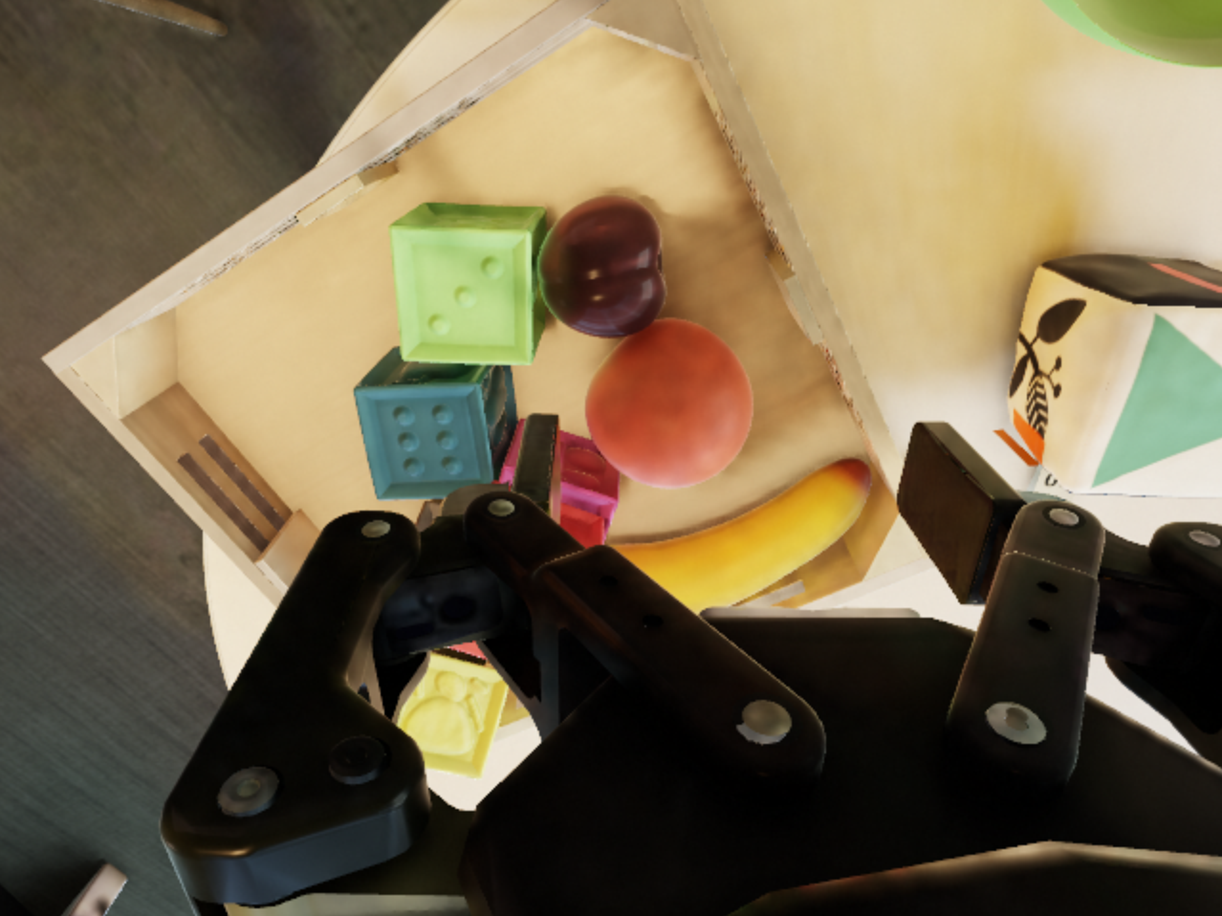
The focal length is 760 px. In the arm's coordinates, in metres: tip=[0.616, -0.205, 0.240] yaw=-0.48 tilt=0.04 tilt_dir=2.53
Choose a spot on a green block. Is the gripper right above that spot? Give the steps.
Green block: at (500, 312)
Where the gripper would land: (681, 263)
Offset right in the image: about -0.075 m
Offset up in the image: about -0.010 m
Image right, in the arm's axes = (cos(yaw), sin(yaw)) = (cos(-0.48), sin(-0.48)) = (0.887, -0.462)
Image up, in the arm's axes = (-sin(yaw), cos(yaw)) = (0.462, 0.887)
Move = offset right * image right + offset up * image up = -0.075 * (0.887, -0.462) + (-0.010) * (0.462, 0.887) = (-0.071, 0.026) m
Target = tip + move = (0.616, -0.205) + (-0.071, 0.026) = (0.545, -0.179) m
Distance to move = sqrt((-0.071)^2 + 0.026^2) = 0.076 m
Lined up (within 0.02 m)? 0.076 >= 0.02, so no
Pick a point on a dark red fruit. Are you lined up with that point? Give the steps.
Dark red fruit: at (599, 259)
Where the gripper would land: (681, 263)
Offset right in the image: about -0.035 m
Offset up in the image: about 0.011 m
Image right, in the arm's axes = (cos(yaw), sin(yaw)) = (cos(-0.48), sin(-0.48)) = (0.887, -0.462)
Image up, in the arm's axes = (-sin(yaw), cos(yaw)) = (0.462, 0.887)
Move = offset right * image right + offset up * image up = -0.035 * (0.887, -0.462) + 0.011 * (0.462, 0.887) = (-0.026, 0.026) m
Target = tip + move = (0.616, -0.205) + (-0.026, 0.026) = (0.590, -0.179) m
Distance to move = sqrt((-0.026)^2 + 0.026^2) = 0.037 m
Lined up (within 0.02 m)? 0.037 >= 0.02, so no
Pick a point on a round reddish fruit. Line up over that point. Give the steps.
Round reddish fruit: at (683, 429)
Where the gripper would land: (681, 263)
Offset right in the image: about 0.000 m
Offset up in the image: about -0.050 m
Image right, in the arm's axes = (cos(yaw), sin(yaw)) = (cos(-0.48), sin(-0.48)) = (0.887, -0.462)
Image up, in the arm's axes = (-sin(yaw), cos(yaw)) = (0.462, 0.887)
Move = offset right * image right + offset up * image up = 0.000 * (0.887, -0.462) + (-0.050) * (0.462, 0.887) = (-0.023, -0.044) m
Target = tip + move = (0.616, -0.205) + (-0.023, -0.044) = (0.593, -0.249) m
Distance to move = sqrt((-0.023)^2 + (-0.044)^2) = 0.050 m
Lined up before moving (within 0.02 m)? 0.050 >= 0.02, so no
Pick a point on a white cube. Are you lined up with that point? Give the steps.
White cube: at (1146, 343)
Where the gripper would land: (681, 263)
Offset right in the image: about 0.164 m
Offset up in the image: about -0.009 m
Image right, in the arm's axes = (cos(yaw), sin(yaw)) = (cos(-0.48), sin(-0.48)) = (0.887, -0.462)
Image up, in the arm's axes = (-sin(yaw), cos(yaw)) = (0.462, 0.887)
Move = offset right * image right + offset up * image up = 0.164 * (0.887, -0.462) + (-0.009) * (0.462, 0.887) = (0.141, -0.084) m
Target = tip + move = (0.616, -0.205) + (0.141, -0.084) = (0.757, -0.289) m
Distance to move = sqrt(0.141^2 + (-0.084)^2) = 0.164 m
Lined up (within 0.02 m)? 0.164 >= 0.02, so no
